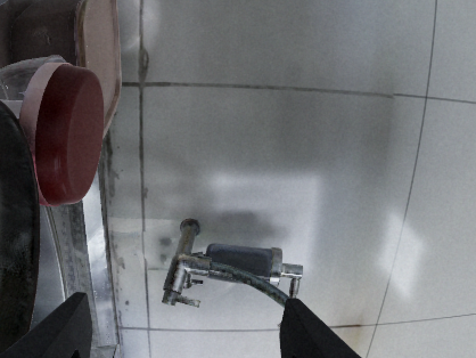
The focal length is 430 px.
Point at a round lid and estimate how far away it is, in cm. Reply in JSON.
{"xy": [73, 102], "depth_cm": 30.4}
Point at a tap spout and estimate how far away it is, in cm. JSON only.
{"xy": [228, 271], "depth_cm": 60.0}
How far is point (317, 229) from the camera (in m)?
0.718
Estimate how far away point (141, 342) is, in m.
0.795
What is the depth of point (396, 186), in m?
0.693
